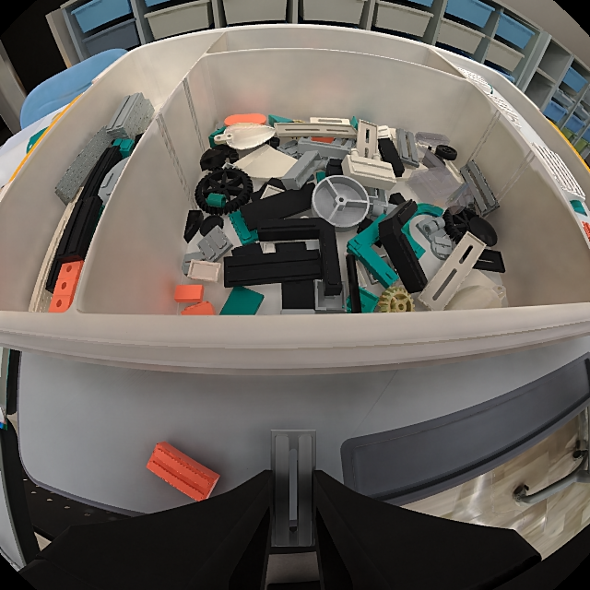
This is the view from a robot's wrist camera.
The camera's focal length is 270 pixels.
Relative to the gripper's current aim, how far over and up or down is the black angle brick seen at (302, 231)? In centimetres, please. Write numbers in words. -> right zero centimetres, up ten centimetres
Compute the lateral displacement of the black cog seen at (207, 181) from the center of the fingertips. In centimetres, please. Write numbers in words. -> left six centimetres
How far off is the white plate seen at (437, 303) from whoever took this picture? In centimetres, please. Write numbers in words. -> thirteen centimetres
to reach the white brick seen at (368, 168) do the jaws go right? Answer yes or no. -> yes
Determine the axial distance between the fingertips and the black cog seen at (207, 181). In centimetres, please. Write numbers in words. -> seven centimetres
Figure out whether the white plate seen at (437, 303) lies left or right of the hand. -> right
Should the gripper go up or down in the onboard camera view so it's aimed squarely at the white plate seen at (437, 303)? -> up
